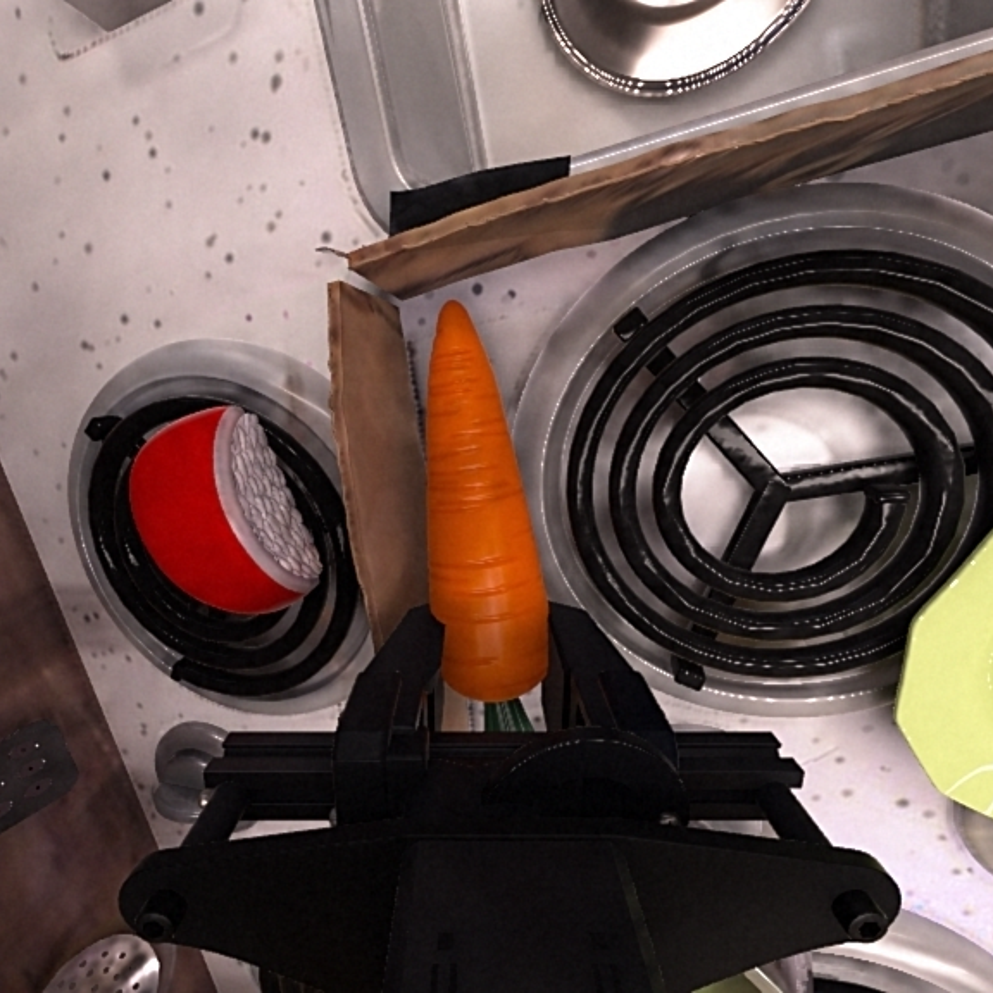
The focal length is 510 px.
- Calculate the gripper-frame translation, excluding approach, that aligns the gripper with the dark grey slotted spatula seen at (43, 749). Reply in plain English.
- Roughly 15 centimeters to the left and 6 centimeters down.
- What's the distance to the dark grey slotted spatula seen at (43, 749) from the camera position? Reply in plain English.
- Around 17 centimeters.
